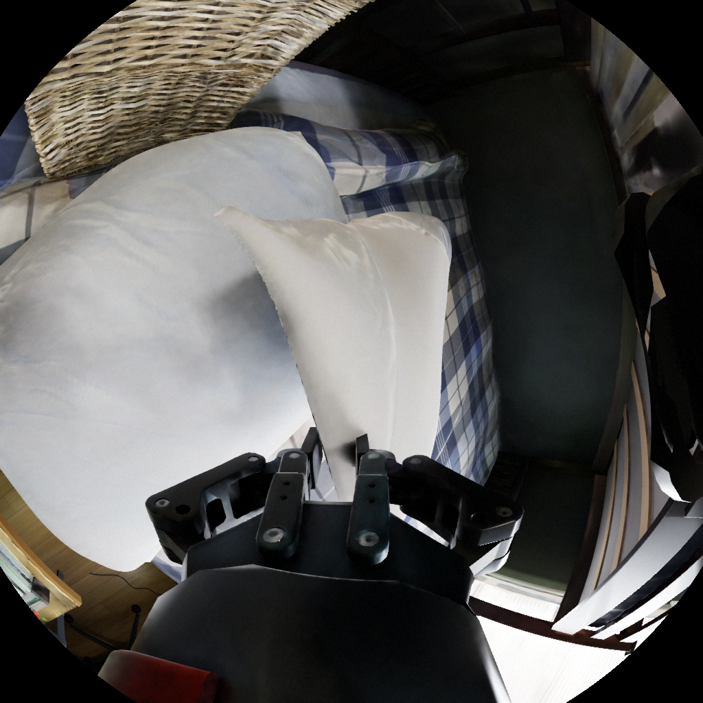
I need to know if the white pillow at pixel <358, 372> is closer than 10 inches to the camera. Answer: Yes.
I need to know if the spot at <84, 375> is closer than 5 inches to the camera. Answer: No.
I need to know if the spot at <495, 406> is closer than 40 inches to the camera. Answer: No.
I need to know if the spot at <294, 90> is closer than 40 inches to the camera. Answer: Yes.
I need to know if the spot at <203, 446> is closer than 5 inches to the camera. Answer: No.
I need to know if the spot at <452, 134> is closer than 20 inches to the camera. Answer: No.
Could you work out the distance between the white pillow at pixel <358, 372> and the spot at <452, 134>? Answer: 56.0 inches.
